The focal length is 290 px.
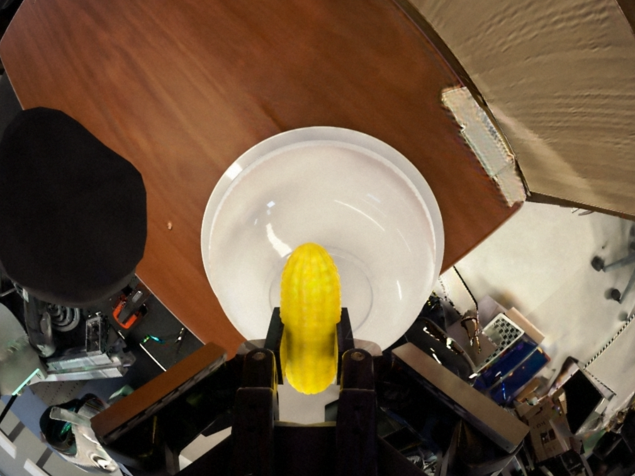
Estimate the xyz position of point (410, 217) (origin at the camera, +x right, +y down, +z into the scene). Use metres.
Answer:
(0.057, -0.013, 0.176)

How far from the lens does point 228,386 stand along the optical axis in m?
0.100

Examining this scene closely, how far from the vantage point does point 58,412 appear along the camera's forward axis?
211 millimetres

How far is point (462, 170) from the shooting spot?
216 millimetres

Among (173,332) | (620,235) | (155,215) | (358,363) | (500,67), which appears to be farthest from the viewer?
(620,235)

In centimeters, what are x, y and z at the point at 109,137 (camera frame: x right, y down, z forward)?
(-19.1, -9.2, 21.2)

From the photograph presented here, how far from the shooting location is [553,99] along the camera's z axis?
0.415 ft

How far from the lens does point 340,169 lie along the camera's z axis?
0.174m

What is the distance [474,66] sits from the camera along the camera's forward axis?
0.573 feet

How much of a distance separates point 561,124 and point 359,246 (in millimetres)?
158

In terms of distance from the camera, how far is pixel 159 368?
355 millimetres

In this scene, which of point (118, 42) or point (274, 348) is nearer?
point (274, 348)

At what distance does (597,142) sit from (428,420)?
0.587 ft

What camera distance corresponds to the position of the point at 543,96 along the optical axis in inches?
5.25

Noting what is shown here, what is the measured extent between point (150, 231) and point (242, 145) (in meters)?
0.117

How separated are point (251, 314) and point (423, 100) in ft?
0.654

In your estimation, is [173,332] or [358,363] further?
[173,332]
